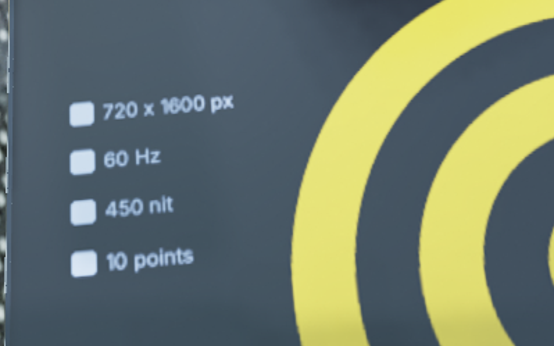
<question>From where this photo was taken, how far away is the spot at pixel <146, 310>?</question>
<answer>~12.2 cm</answer>
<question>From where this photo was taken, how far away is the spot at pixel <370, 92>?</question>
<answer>~12.9 cm</answer>
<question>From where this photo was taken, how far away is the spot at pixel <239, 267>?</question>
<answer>~12.3 cm</answer>
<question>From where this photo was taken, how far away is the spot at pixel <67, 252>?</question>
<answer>~12.4 cm</answer>
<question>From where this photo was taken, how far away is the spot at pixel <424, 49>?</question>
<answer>~13.0 cm</answer>
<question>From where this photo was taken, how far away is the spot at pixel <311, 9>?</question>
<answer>~13.3 cm</answer>
